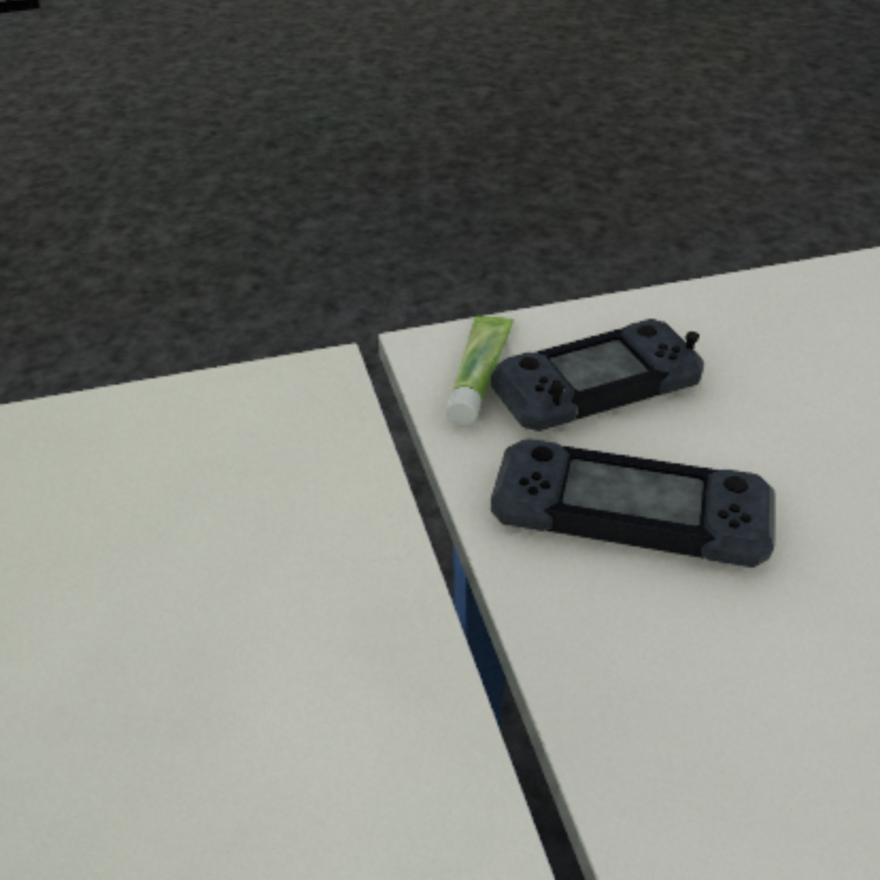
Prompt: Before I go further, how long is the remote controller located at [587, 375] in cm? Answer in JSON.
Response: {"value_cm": 17.7}

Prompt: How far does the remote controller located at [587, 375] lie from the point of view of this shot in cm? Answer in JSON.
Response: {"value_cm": 79.8}

